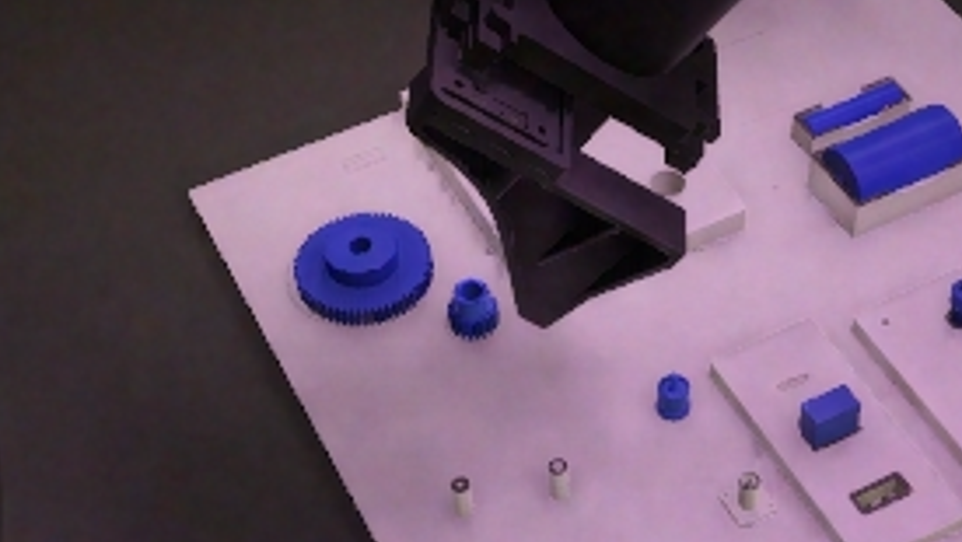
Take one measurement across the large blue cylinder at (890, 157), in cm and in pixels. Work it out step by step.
Physical size: about 6.0 cm
Opposite edges: (839, 179), (961, 127)
Size in the image = sqrt((961 - 839)^2 + (179 - 127)^2) = 133 px
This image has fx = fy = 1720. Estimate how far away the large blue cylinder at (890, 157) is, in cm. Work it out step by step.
Depth = focal length * physical size / size in the image = 1720 * 6.0 / 133 = 77.6 cm
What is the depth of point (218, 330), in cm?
77.7
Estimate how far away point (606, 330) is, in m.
0.754
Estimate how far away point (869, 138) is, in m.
0.768
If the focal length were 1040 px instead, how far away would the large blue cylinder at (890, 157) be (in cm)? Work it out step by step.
Depth = focal length * physical size / size in the image = 1040 * 6.0 / 133 = 46.9 cm
